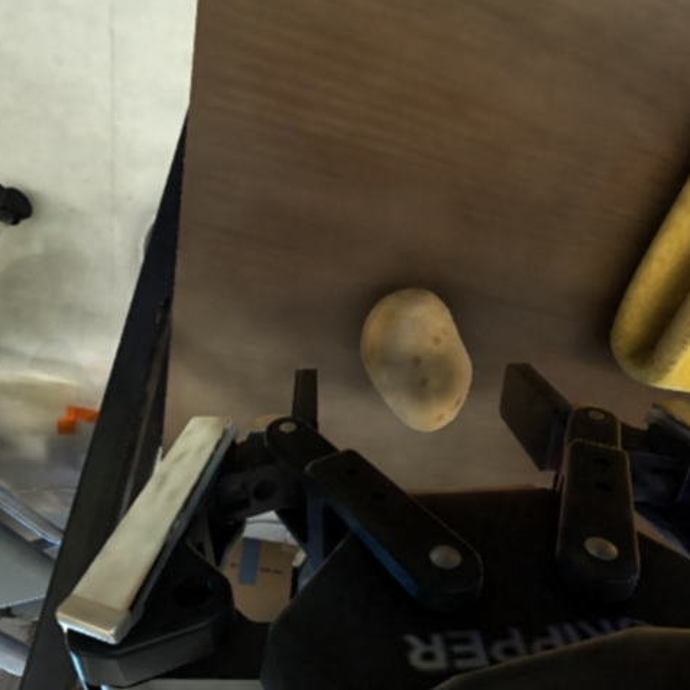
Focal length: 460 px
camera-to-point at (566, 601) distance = 7 cm
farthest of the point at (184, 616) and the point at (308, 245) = the point at (308, 245)
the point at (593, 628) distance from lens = 7 cm
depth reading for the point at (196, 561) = 8 cm
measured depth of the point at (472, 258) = 18 cm
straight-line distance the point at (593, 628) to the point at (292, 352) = 16 cm
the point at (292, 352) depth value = 20 cm
